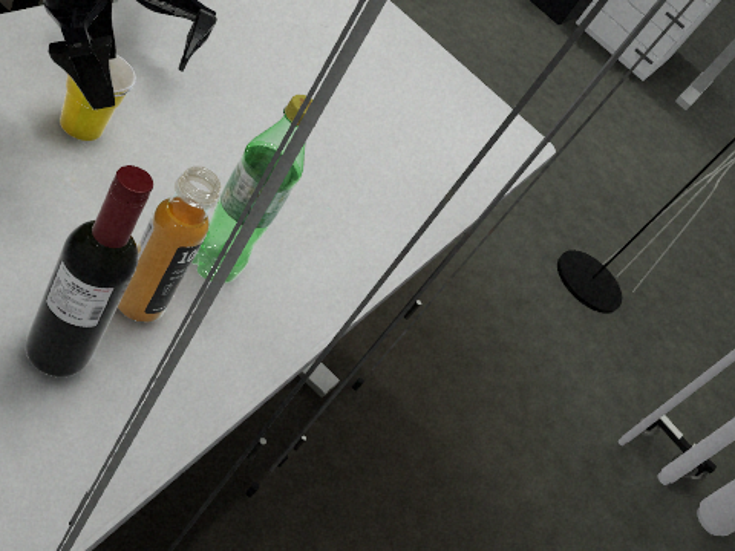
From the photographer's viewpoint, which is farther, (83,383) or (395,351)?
(395,351)

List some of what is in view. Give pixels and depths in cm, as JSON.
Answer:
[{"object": "orange juice bottle", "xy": [161, 268], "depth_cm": 84.7}, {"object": "dark wine bottle", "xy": [94, 293], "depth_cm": 73.5}]

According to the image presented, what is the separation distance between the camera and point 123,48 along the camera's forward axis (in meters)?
1.17

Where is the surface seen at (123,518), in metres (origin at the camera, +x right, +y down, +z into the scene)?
(-0.208, 0.207, 0.765)

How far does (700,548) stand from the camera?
225.8 cm

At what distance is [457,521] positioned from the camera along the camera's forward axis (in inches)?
76.08

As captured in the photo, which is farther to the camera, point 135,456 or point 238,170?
point 238,170

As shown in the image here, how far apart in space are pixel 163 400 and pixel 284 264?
260mm

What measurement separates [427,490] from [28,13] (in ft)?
4.18

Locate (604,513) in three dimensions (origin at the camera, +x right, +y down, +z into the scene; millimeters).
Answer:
(575, 579, 2169)

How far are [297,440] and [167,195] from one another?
0.75 meters

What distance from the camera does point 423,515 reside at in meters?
1.90

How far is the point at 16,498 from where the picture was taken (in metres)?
0.73

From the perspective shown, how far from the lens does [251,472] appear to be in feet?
5.78

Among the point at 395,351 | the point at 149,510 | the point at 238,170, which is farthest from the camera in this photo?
the point at 395,351

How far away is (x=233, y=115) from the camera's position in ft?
3.92

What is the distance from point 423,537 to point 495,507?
0.754 ft

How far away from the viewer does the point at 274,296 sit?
1019 mm
